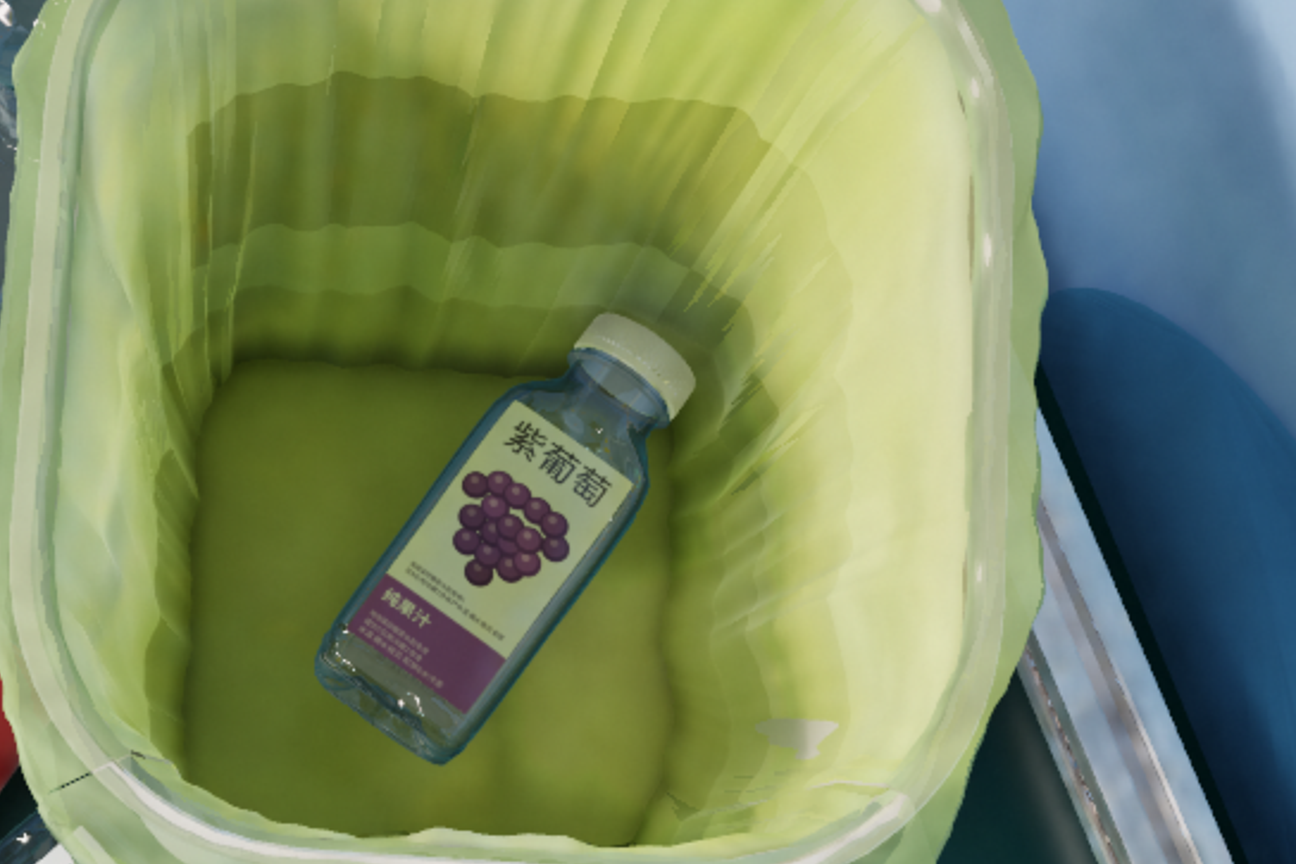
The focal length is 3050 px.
* **width across the plastic bottle at [525, 562]:** 2.2 inches
* **the plastic bottle at [525, 562]/the bin at [365, 858] farther from lens:** the plastic bottle
* **est. length of the plastic bottle at [525, 562]:** 5.5 inches
